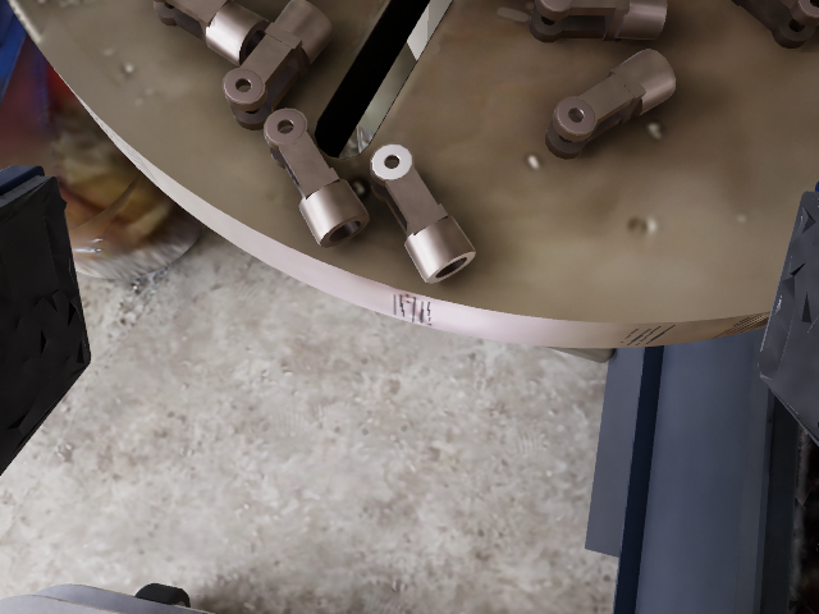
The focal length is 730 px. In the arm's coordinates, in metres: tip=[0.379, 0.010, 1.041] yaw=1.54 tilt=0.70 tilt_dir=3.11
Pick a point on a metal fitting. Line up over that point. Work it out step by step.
Metal fitting: at (289, 152)
Spot straight below the gripper: (400, 479)
Error right in the picture ≈ -0.031 m
Error up in the picture ≈ 0.051 m
Picture right, in the arm's axes = (cos(yaw), sin(yaw)) = (cos(1.54), sin(1.54)) = (0.031, 1.000)
Picture up, in the arm's axes = (-sin(yaw), cos(yaw)) = (-1.000, 0.031)
Move = error right · picture right + error up · picture up = -0.031 · (0.031, 1.000) + 0.051 · (-1.000, 0.031) = (-0.052, -0.029) m
Goal = tip + move = (0.379, 0.010) + (-0.052, -0.029) = (0.327, -0.019) m
Distance to move = √((-0.052)² + (-0.029)²) = 0.060 m
Lined up already (within 0.02 m)? 0.060 ≥ 0.02, so no
